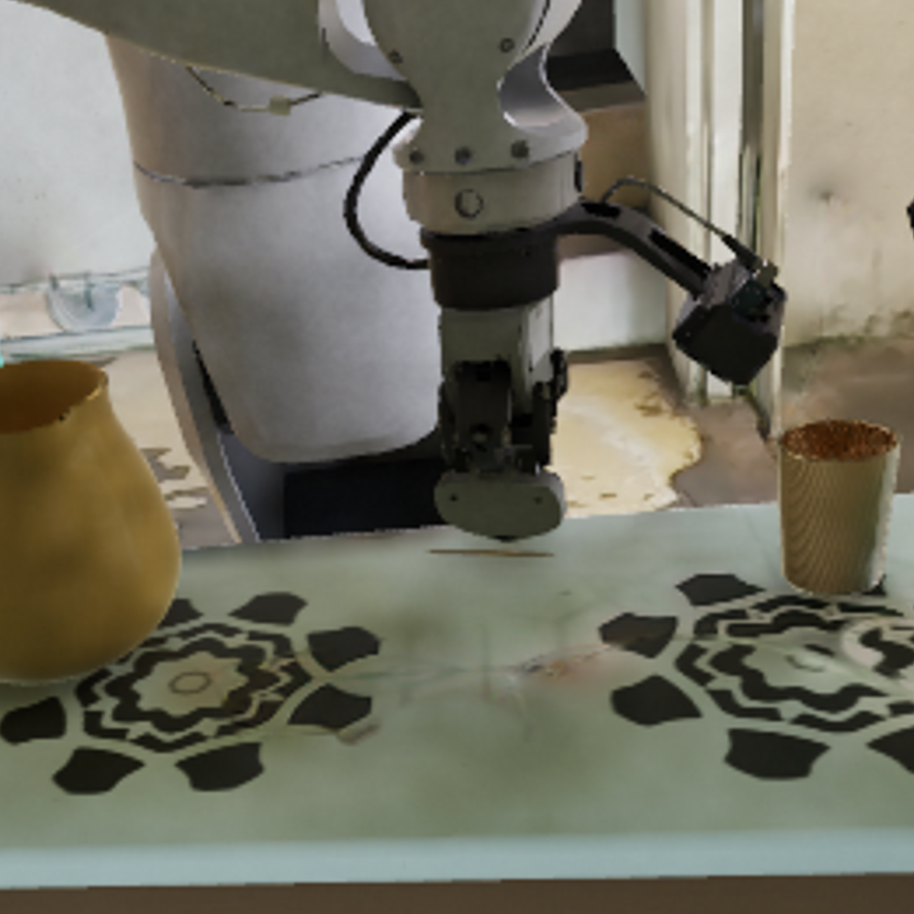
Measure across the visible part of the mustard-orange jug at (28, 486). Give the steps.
Physical span ≈ 15.7 cm
Opposite edges: (8, 364), (61, 682)
Span in the image = √((61 - 8)² + (682 - 364)²) = 322 px
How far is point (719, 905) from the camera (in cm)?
48.6
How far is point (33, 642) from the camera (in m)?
0.593
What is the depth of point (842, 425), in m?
0.598
